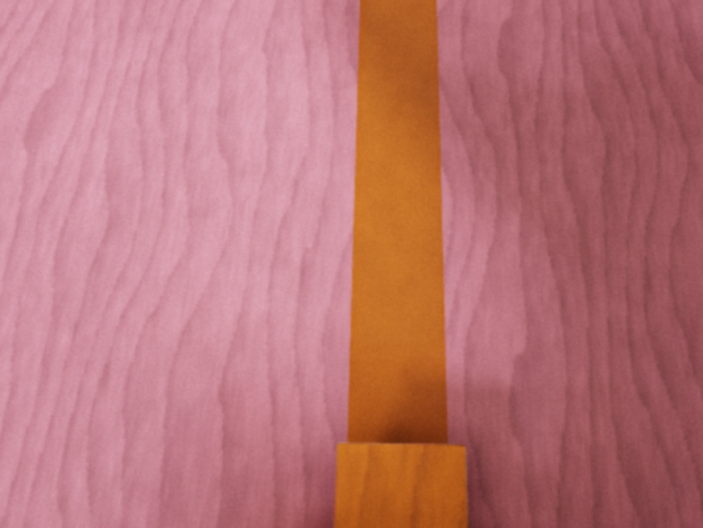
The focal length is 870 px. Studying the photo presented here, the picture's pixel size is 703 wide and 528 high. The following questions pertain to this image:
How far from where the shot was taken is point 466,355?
0.126m

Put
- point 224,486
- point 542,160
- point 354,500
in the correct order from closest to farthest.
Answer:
point 354,500 < point 224,486 < point 542,160

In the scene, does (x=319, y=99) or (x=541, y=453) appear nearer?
(x=541, y=453)

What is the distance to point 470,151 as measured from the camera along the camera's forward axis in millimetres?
143

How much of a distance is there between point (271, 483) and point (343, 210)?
0.145ft

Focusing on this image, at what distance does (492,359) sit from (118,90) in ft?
0.260

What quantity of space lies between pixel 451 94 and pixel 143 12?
5.9 centimetres

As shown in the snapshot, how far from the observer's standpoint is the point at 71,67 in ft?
0.503

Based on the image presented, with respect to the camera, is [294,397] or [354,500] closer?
[354,500]

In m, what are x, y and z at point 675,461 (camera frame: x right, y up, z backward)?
(0.044, -0.027, -0.118)

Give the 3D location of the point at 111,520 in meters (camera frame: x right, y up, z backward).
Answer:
(-0.032, -0.035, -0.117)

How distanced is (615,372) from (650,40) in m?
0.064

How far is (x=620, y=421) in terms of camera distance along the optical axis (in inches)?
4.76

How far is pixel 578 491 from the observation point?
0.117m

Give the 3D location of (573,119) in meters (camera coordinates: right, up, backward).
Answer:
(0.037, 0.024, -0.145)

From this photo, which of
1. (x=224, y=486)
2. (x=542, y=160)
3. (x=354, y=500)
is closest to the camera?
(x=354, y=500)

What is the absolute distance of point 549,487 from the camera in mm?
117

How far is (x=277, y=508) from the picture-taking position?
0.117 metres

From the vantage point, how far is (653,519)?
115mm

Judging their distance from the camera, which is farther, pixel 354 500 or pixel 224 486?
pixel 224 486

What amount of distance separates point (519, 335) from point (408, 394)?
0.061ft

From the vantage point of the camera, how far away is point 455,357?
0.414 feet

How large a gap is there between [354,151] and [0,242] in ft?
0.191
